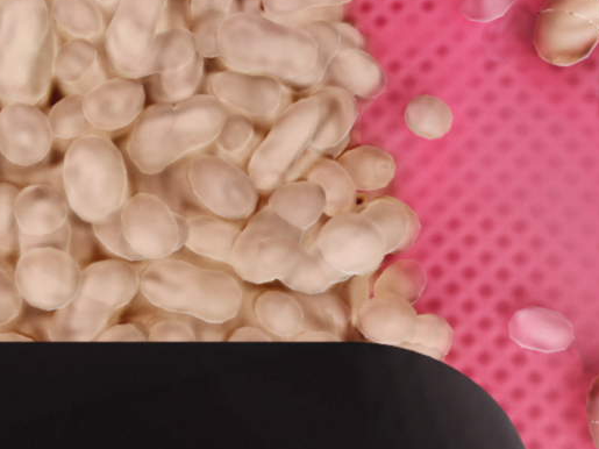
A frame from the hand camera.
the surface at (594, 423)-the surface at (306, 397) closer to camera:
The surface at (306, 397)
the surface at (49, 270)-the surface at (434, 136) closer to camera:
The surface at (49, 270)
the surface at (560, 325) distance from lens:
7.8 inches
